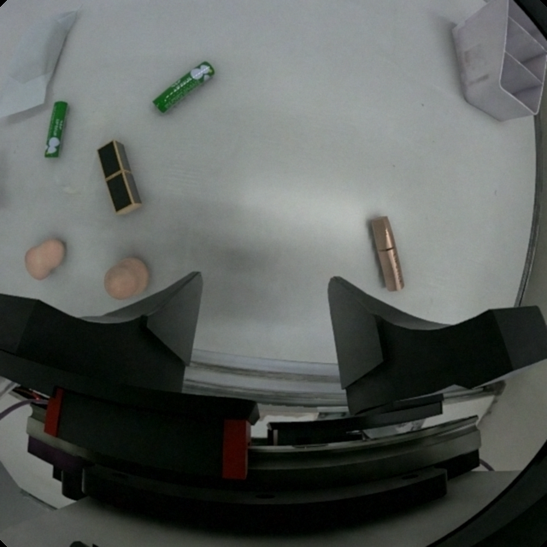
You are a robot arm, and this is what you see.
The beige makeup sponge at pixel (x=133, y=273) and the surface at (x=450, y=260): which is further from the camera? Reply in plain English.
That would be the surface at (x=450, y=260).

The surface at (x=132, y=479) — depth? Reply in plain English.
Approximately 24 mm.

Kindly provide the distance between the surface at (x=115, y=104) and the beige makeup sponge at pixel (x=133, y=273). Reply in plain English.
Straight line: 191 mm.

